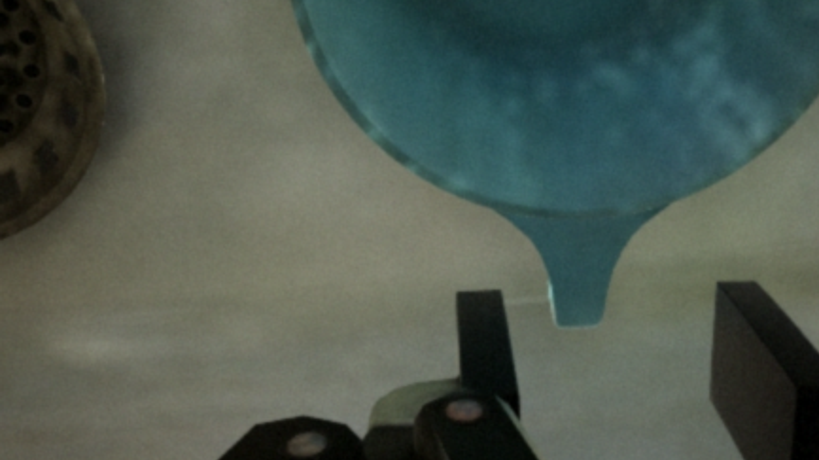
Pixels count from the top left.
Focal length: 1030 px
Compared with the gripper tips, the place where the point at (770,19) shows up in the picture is higher.
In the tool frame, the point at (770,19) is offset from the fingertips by 3.7cm right, 4.7cm up and 4.2cm forward.
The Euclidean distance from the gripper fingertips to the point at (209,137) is 11.7cm.
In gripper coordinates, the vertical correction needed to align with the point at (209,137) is 1.5cm up.
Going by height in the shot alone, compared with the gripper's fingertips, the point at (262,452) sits lower.
